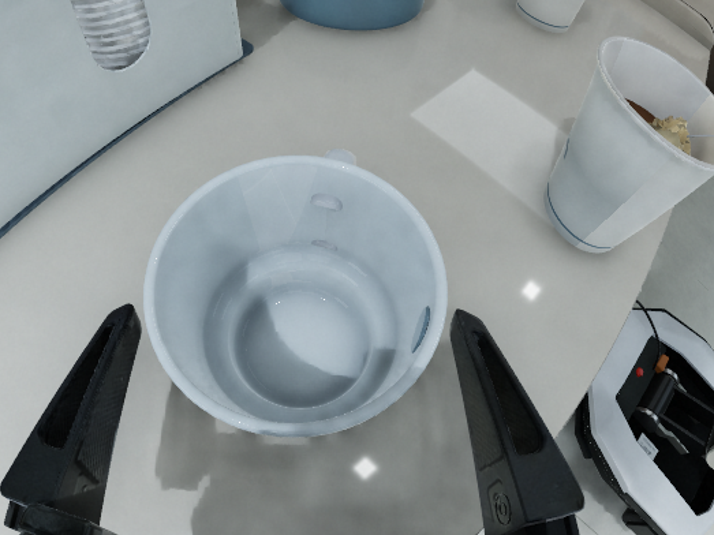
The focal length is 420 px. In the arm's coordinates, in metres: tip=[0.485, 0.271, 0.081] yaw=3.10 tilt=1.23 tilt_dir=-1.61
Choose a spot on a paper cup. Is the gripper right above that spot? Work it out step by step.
Paper cup: at (661, 142)
Going straight down, the gripper lands at: (297, 354)
Error right in the picture ≈ 0.124 m
Error up in the picture ≈ 0.039 m
Picture right, in the arm's axes = (cos(yaw), sin(yaw)) = (cos(3.10), sin(3.10)) = (-0.999, 0.042)
Picture up, in the arm's axes = (-sin(yaw), cos(yaw)) = (-0.042, -0.999)
Move = error right × picture right + error up × picture up = 0.124 × (-0.999, 0.042) + 0.039 × (-0.042, -0.999) = (-0.126, -0.034) m
New position = tip + move = (0.485, 0.271) + (-0.126, -0.034) = (0.359, 0.237) m
Length of the move = √((-0.126)² + (-0.034)²) = 0.131 m
Lined up (within 0.02 m)? 0.131 ≥ 0.02, so no
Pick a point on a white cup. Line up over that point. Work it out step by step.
White cup: at (273, 298)
Going straight down, the gripper lands at: (297, 354)
Error right in the picture ≈ -0.010 m
Error up in the picture ≈ 0.022 m
Picture right, in the arm's axes = (cos(yaw), sin(yaw)) = (cos(3.10), sin(3.10)) = (-0.999, 0.042)
Picture up, in the arm's axes = (-sin(yaw), cos(yaw)) = (-0.042, -0.999)
Move = error right × picture right + error up × picture up = -0.010 × (-0.999, 0.042) + 0.022 × (-0.042, -0.999) = (0.009, -0.022) m
New position = tip + move = (0.485, 0.271) + (0.009, -0.022) = (0.494, 0.249) m
Length of the move = √(0.009² + (-0.022)²) = 0.024 m
Lined up to begin with (within 0.02 m)? 0.024 ≥ 0.02, so no
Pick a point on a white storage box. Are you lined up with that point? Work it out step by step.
White storage box: at (17, 86)
Going straight down, the gripper lands at: (297, 354)
Error right in the picture ≈ -0.127 m
Error up in the picture ≈ 0.091 m
Picture right, in the arm's axes = (cos(yaw), sin(yaw)) = (cos(3.10), sin(3.10)) = (-0.999, 0.042)
Picture up, in the arm's axes = (-sin(yaw), cos(yaw)) = (-0.042, -0.999)
Move = error right × picture right + error up × picture up = -0.127 × (-0.999, 0.042) + 0.091 × (-0.042, -0.999) = (0.123, -0.096) m
New position = tip + move = (0.485, 0.271) + (0.123, -0.096) = (0.608, 0.175) m
Length of the move = √(0.123² + (-0.096)²) = 0.156 m
Lined up (within 0.02 m)? 0.156 ≥ 0.02, so no
